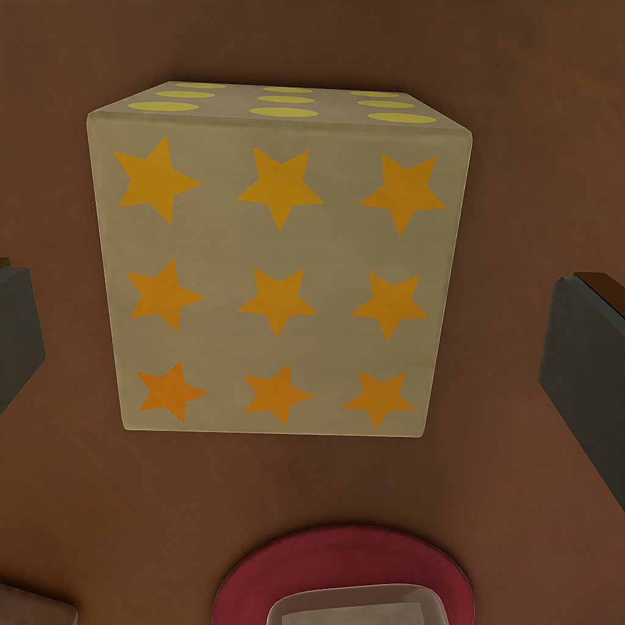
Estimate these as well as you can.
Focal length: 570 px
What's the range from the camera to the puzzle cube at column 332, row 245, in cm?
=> I'd say 8.4 centimeters.
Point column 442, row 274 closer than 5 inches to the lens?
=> Yes
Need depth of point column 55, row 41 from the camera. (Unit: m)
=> The camera is 0.119 meters from point column 55, row 41.
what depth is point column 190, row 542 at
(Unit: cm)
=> It's about 18.4 centimeters away.
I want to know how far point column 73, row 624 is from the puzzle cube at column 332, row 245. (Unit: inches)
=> Approximately 6.8 inches.
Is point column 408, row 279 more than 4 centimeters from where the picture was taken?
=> Yes
